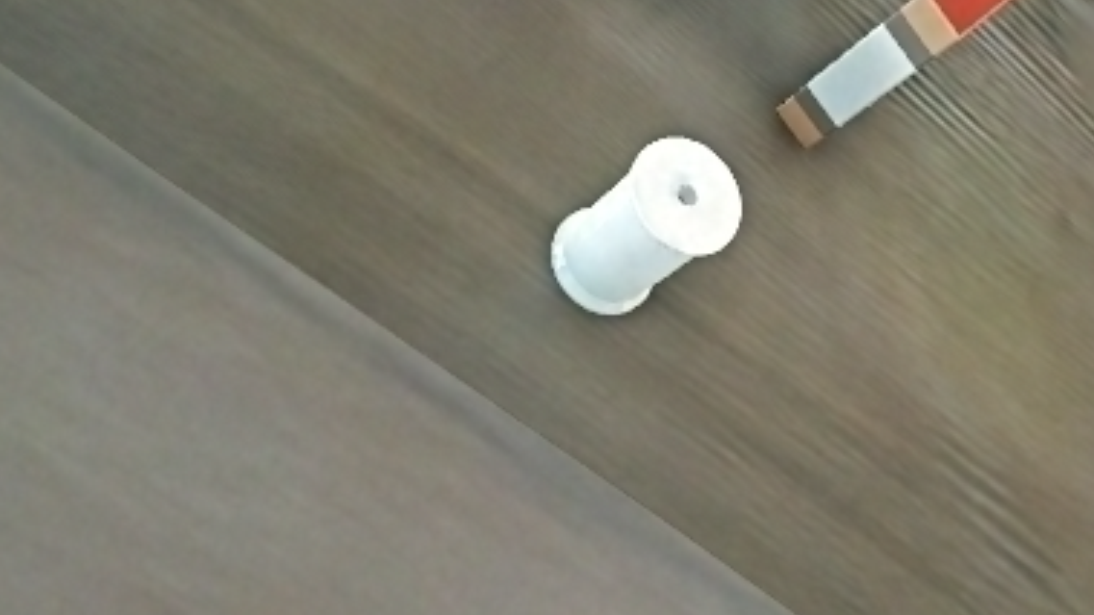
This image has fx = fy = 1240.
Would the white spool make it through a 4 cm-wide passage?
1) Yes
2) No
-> 1)
